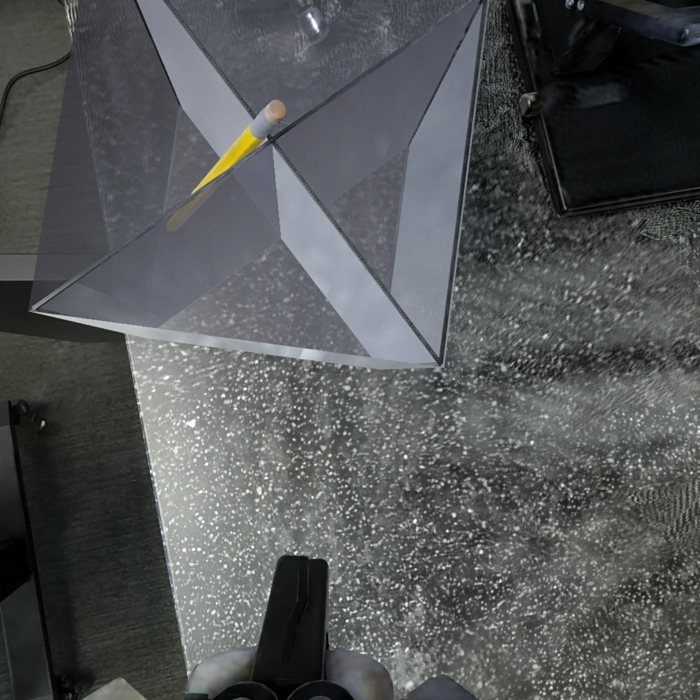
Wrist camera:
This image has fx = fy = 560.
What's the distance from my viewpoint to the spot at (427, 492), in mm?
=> I'd estimate 365mm.
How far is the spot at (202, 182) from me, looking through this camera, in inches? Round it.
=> Approximately 10in.
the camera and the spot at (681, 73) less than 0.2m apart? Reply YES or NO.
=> NO
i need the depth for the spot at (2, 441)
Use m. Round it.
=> Maybe 1.06m.
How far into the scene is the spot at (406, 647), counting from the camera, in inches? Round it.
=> 14in.
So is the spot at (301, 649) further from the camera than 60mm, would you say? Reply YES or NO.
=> YES
